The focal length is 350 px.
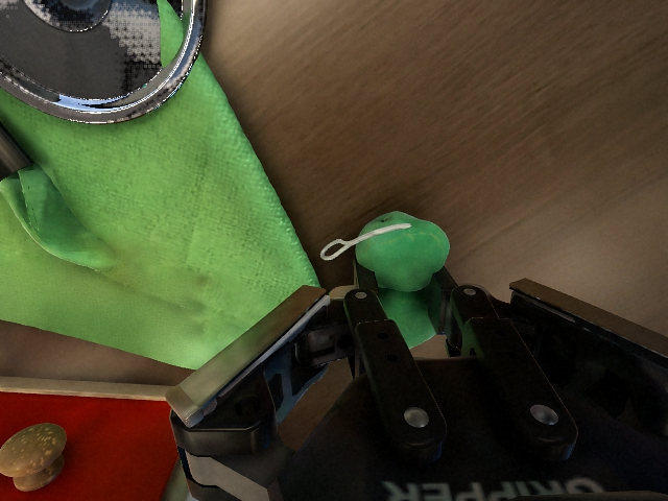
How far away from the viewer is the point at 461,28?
14.1cm

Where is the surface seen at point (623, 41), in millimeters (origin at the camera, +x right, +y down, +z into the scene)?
(119, -86, 144)

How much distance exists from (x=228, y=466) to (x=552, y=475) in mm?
65

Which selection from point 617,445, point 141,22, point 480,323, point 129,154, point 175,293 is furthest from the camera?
point 175,293

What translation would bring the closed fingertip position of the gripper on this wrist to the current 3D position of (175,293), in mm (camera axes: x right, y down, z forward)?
(-111, 12, 11)

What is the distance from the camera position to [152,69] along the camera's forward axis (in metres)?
0.14

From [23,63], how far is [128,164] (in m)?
0.05

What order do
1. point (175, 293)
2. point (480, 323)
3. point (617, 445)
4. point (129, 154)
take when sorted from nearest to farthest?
1. point (617, 445)
2. point (480, 323)
3. point (129, 154)
4. point (175, 293)

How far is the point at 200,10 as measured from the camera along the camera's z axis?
13.0cm

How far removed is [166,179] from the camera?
15.8 centimetres

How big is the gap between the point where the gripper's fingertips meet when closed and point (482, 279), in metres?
0.05

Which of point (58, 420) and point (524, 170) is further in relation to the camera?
point (58, 420)

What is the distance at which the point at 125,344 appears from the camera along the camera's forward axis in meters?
0.20

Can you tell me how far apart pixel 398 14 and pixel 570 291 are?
164 millimetres

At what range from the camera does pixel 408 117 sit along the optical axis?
153 millimetres

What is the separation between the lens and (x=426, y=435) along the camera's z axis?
0.216ft

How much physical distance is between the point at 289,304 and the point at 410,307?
0.06 metres

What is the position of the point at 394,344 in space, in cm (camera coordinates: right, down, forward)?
(1.6, 2.5, 9.1)

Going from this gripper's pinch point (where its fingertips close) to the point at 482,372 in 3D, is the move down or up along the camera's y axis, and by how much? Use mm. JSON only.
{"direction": "down", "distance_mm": 21}

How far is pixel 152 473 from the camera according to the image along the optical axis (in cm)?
16.4

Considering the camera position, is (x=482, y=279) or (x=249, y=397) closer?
(x=249, y=397)

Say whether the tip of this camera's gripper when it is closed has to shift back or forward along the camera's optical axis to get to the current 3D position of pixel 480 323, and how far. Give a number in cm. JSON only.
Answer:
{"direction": "back", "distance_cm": 7.1}

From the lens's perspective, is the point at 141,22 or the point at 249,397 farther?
the point at 141,22

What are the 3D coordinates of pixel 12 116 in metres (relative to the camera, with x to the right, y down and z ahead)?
(-0.135, -0.056, 0.147)

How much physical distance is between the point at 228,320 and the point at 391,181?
4.43 inches

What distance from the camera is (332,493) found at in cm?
6.3

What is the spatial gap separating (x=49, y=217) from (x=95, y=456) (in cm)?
11.5
